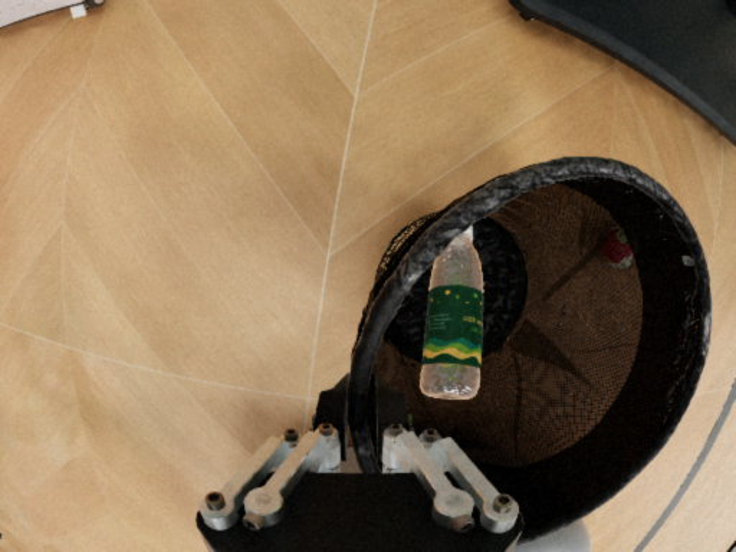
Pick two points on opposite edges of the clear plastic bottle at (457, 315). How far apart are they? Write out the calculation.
Real size ≈ 5.2 cm
Opposite edges: (427, 313), (482, 317)
Apparent size = √((482 − 427)² + (317 − 313)²) = 55 px
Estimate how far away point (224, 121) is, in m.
0.38
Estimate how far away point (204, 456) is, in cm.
47.3
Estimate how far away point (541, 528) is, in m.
0.17
